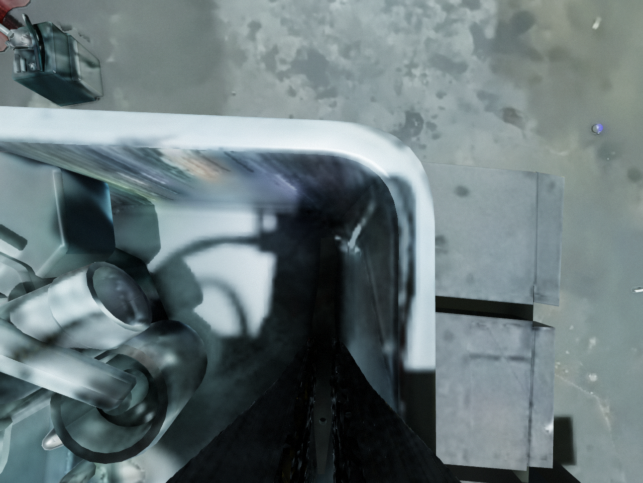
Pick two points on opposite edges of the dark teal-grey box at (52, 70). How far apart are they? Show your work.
True size ~ 12.9 cm
Edges: (39, 94), (72, 36)
Apparent size = sqrt((72 - 39)**2 + (94 - 36)**2) = 67 px
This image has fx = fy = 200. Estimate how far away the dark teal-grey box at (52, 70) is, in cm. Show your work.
Depth = focal length * true size / apparent size = 200 * 12.9 / 67 = 38.5 cm
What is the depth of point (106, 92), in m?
0.427
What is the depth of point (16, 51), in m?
0.359
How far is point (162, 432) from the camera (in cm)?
7.1
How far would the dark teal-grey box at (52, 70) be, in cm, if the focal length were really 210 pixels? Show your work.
Depth = focal length * true size / apparent size = 210 * 12.9 / 67 = 40.4 cm
